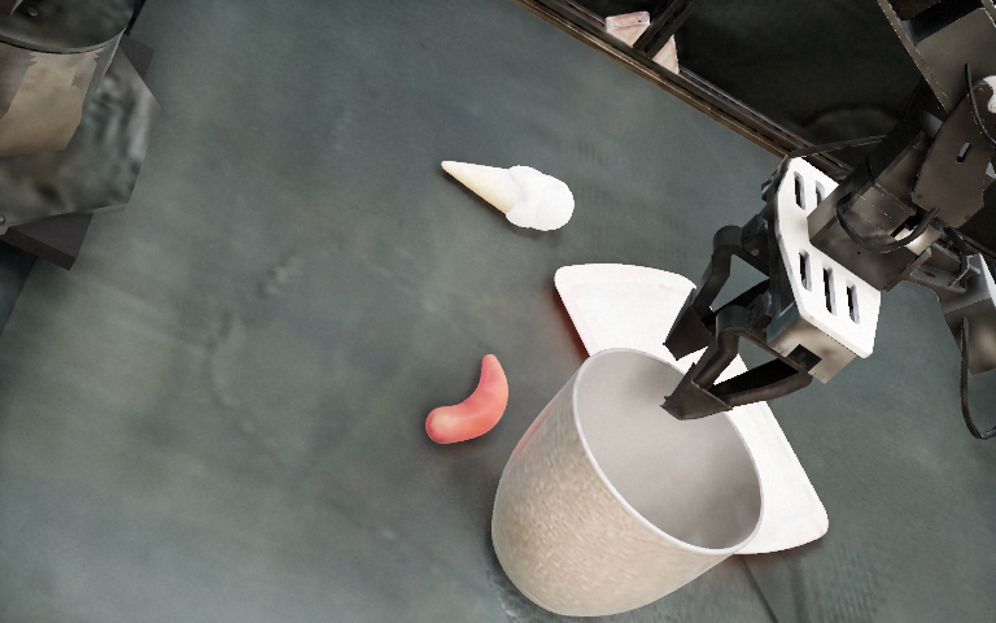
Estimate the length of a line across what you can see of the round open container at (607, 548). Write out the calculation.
Real size: about 11.3 cm
Edges: (536, 418), (698, 574)
Size in pixels = sqrt((698 - 536)^2 + (574 - 418)^2) = 225 px
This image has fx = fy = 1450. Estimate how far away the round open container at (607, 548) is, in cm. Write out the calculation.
Depth = focal length * real size / size in pixels = 1450 * 11.3 / 225 = 72.8 cm
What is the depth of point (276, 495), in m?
0.72
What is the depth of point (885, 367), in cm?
116.2
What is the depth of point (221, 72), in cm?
90.7
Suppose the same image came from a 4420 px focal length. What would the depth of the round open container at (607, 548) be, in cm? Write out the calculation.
Depth = focal length * real size / size in pixels = 4420 * 11.3 / 225 = 222.0 cm
